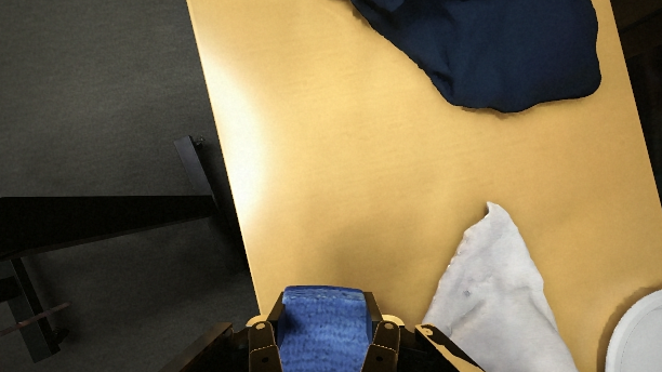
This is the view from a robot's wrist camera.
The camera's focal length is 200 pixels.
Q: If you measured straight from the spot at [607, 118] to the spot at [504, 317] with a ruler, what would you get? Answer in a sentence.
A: The distance from the spot at [607, 118] to the spot at [504, 317] is 10.0 in.
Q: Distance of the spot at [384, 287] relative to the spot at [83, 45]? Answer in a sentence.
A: The distance from the spot at [83, 45] to the spot at [384, 287] is 59.5 in.
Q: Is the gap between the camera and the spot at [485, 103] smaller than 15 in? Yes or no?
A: yes
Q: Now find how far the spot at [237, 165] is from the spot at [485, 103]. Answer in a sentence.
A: As the crow flies, the spot at [485, 103] to the spot at [237, 165] is 10.0 in.
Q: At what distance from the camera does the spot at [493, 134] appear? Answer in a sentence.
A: The z-distance from the camera to the spot at [493, 134] is 8.7 in.
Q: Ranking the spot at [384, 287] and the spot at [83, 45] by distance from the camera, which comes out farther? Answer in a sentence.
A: Ranking the spot at [384, 287] and the spot at [83, 45] by depth, the farther comes out as the spot at [83, 45].
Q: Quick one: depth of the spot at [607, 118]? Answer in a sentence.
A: The spot at [607, 118] is at a depth of 9.1 in.
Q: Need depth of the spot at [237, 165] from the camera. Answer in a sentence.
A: The camera sees the spot at [237, 165] at a depth of 7.9 in.
